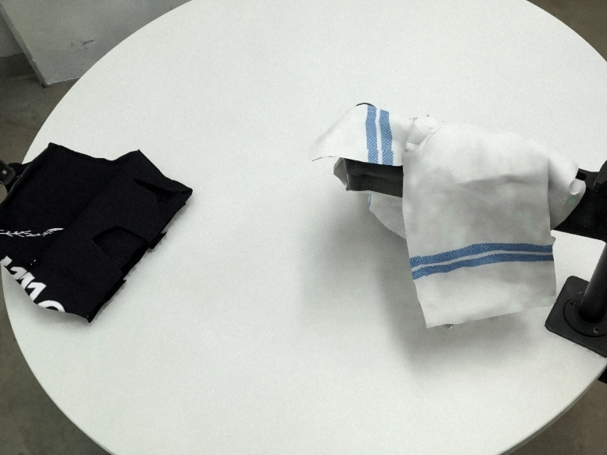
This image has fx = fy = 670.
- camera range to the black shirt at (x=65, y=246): 0.850 m
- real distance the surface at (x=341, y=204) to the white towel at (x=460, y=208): 0.292 m
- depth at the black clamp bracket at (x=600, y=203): 0.572 m
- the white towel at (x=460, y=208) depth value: 0.619 m
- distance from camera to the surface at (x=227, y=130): 1.000 m
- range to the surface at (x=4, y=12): 1.977 m
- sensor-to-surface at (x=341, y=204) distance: 0.895 m
